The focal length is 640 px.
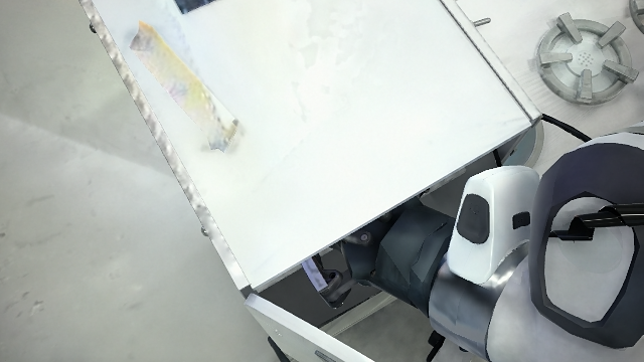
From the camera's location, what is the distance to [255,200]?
45.4cm

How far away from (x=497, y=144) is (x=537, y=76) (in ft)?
1.609

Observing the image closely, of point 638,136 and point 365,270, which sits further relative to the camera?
point 365,270

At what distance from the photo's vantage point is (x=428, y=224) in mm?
464

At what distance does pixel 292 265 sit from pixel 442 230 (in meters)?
0.109

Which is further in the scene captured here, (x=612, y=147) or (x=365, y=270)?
(x=365, y=270)

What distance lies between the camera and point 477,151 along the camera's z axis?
0.467 meters

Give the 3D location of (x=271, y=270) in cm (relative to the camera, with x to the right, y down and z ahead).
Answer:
(-3.5, 6.2, 43.8)

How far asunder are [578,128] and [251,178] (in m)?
0.591

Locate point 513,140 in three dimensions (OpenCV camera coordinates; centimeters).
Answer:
(15.5, -3.3, 51.6)

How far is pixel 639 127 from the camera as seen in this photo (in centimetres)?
36.3

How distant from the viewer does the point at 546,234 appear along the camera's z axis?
1.134ft

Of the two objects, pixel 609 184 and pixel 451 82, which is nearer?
pixel 609 184

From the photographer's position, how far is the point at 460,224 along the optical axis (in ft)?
1.373

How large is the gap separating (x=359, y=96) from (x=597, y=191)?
204 mm

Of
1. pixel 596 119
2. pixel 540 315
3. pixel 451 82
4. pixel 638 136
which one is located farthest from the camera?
pixel 596 119

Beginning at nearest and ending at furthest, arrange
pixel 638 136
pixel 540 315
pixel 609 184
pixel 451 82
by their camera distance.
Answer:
pixel 609 184, pixel 638 136, pixel 540 315, pixel 451 82

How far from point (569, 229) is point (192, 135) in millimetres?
271

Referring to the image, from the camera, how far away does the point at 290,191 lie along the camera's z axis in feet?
1.498

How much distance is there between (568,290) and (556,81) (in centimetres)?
61.5

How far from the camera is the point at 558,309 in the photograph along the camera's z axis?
35.2 cm

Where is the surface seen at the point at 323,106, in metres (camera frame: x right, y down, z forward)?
(0.001, -0.056, 0.478)

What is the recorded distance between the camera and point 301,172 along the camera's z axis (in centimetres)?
46.1
